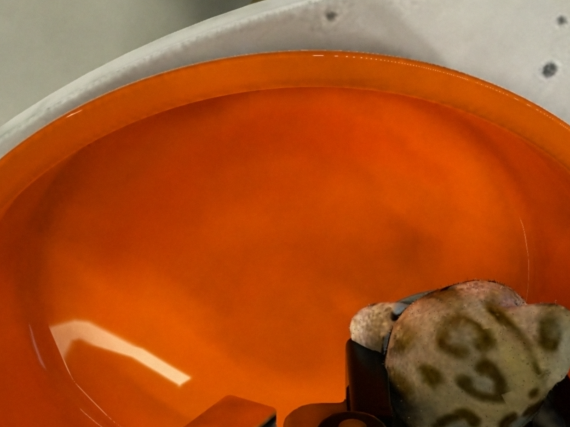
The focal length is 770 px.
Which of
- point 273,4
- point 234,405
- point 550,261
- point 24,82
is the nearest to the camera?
point 234,405

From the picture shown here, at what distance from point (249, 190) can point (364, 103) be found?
0.03m

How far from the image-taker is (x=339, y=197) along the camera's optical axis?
0.18 m

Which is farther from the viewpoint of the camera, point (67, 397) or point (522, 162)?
point (67, 397)

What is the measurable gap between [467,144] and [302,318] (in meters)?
0.06

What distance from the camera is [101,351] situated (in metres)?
0.20

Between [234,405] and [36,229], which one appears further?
[36,229]

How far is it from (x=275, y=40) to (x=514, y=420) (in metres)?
0.09

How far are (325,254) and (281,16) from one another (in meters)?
0.06

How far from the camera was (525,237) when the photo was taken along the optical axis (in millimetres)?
187

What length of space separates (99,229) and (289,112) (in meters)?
0.05

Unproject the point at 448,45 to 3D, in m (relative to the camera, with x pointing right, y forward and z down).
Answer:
(0.035, 0.162, -0.036)

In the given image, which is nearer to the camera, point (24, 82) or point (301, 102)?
point (301, 102)

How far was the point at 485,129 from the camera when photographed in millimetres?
162

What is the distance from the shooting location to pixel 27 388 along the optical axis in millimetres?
190

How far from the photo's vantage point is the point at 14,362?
18.5cm

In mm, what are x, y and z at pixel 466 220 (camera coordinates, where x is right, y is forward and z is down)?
(44, 183, 2)

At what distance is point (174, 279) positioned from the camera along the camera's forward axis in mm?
185

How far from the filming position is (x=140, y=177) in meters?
0.17

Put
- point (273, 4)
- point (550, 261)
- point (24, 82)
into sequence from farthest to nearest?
1. point (24, 82)
2. point (550, 261)
3. point (273, 4)

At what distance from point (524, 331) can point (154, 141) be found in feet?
0.28

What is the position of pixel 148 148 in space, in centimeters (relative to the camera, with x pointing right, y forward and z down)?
(-3.0, 16.7, -1.4)

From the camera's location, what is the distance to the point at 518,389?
13.4 cm
